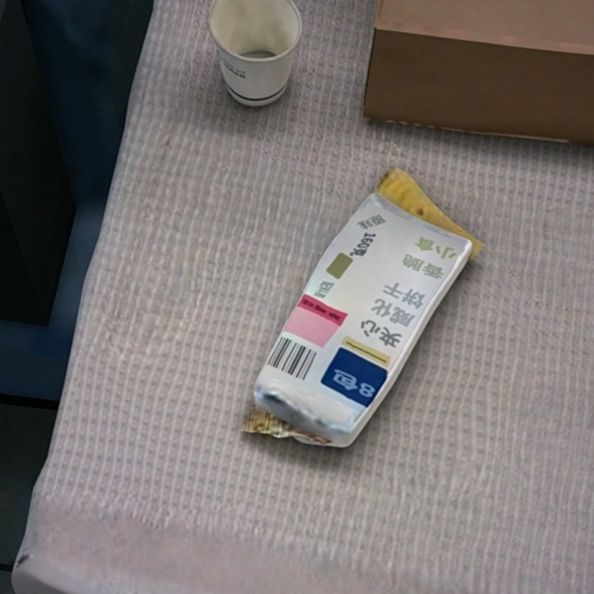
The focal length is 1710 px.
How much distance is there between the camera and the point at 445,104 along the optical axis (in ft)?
4.45

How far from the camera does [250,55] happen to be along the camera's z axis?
1409mm

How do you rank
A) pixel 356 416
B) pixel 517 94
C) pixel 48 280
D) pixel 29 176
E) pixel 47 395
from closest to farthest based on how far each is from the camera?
pixel 356 416
pixel 517 94
pixel 29 176
pixel 48 280
pixel 47 395

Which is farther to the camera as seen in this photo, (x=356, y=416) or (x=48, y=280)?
(x=48, y=280)

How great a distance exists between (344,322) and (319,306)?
0.02 m

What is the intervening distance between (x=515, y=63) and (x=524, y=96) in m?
0.04

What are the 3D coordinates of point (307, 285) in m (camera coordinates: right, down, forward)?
(0.008, -0.009, 1.283)

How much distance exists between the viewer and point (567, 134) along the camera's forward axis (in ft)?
4.50

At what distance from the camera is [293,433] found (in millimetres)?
1250

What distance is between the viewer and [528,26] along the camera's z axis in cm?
128.5

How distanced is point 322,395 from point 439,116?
0.891 ft

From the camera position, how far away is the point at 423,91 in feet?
4.41

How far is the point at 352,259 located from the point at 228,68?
0.19 meters

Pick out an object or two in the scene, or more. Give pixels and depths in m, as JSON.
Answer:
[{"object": "white paper cup", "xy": [253, 79], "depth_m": 1.347}]

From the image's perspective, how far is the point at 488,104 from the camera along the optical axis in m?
1.35

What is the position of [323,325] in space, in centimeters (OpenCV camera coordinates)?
(2.0, 2.1, 126.3)

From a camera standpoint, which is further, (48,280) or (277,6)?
(48,280)

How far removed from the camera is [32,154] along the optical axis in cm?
161.3
